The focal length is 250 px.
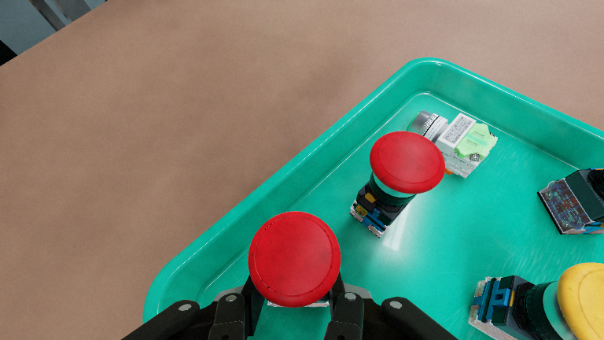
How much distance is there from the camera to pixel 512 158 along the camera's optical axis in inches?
8.66

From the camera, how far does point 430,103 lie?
0.258 metres

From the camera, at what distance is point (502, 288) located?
0.143m

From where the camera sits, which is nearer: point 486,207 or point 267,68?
point 486,207

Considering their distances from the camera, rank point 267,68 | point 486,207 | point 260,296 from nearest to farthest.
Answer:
point 260,296 < point 486,207 < point 267,68

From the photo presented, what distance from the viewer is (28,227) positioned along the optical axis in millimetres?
243

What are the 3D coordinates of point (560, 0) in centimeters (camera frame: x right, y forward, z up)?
(41.7, 40.4, 27.4)

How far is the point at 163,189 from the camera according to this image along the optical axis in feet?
0.844

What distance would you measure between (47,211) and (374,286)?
12.49 inches

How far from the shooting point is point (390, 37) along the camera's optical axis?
0.374m

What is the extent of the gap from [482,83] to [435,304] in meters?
0.200

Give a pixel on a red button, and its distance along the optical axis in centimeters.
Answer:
[289, 245], 10.4 centimeters

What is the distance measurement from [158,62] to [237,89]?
14.2cm

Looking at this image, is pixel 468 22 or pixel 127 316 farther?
pixel 468 22

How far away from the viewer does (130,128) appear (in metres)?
0.303

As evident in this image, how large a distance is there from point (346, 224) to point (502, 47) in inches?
14.18

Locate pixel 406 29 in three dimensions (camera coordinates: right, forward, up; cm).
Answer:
(15.9, 38.2, 21.5)

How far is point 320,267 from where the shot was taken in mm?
99
